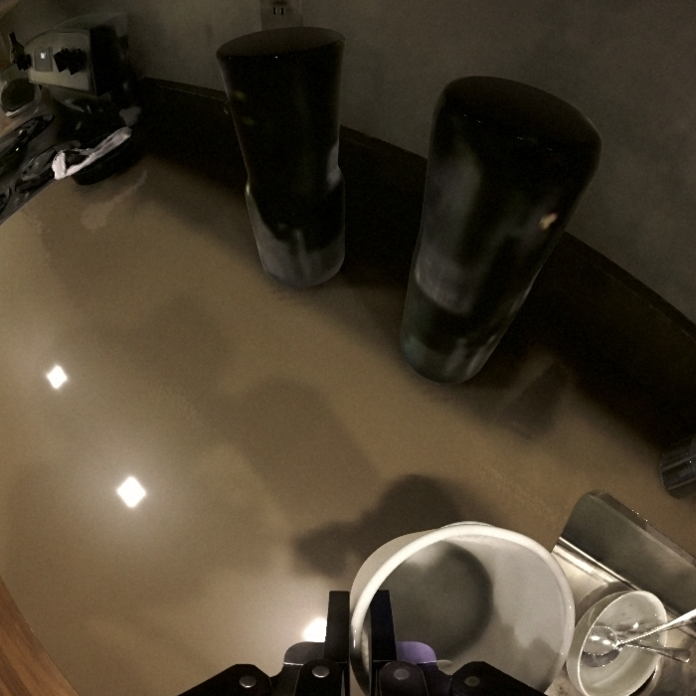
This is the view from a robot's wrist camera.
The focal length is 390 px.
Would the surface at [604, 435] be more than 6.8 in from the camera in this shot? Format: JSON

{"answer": true}

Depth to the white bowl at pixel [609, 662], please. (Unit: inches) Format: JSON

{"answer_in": 11.9}

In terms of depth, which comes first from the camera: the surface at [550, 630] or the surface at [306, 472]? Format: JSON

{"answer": "surface at [550, 630]"}

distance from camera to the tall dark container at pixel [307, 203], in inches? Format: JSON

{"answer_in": 12.8}

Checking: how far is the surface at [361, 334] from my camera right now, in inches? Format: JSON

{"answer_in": 15.4}

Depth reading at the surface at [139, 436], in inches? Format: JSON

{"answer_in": 13.1}

